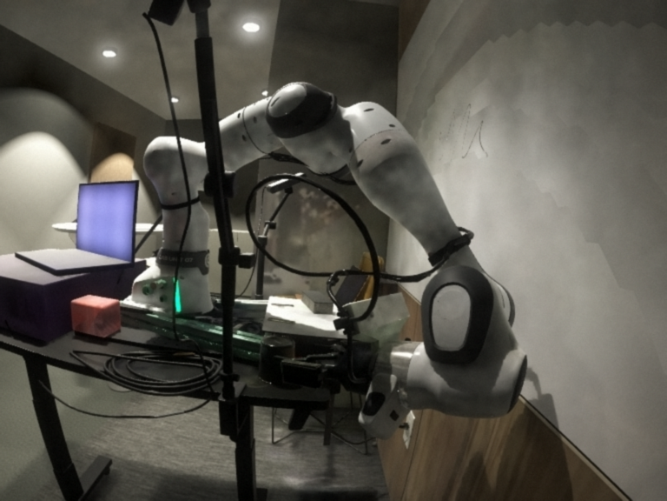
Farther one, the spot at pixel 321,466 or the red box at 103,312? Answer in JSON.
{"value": "spot at pixel 321,466"}
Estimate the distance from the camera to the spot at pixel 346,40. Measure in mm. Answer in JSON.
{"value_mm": 1791}
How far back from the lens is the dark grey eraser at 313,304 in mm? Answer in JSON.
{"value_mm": 818}
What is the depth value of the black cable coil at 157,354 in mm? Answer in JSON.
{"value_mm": 572}
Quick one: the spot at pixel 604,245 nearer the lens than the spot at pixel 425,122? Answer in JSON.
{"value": true}
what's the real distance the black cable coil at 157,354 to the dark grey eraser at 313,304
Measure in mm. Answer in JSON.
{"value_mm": 383}
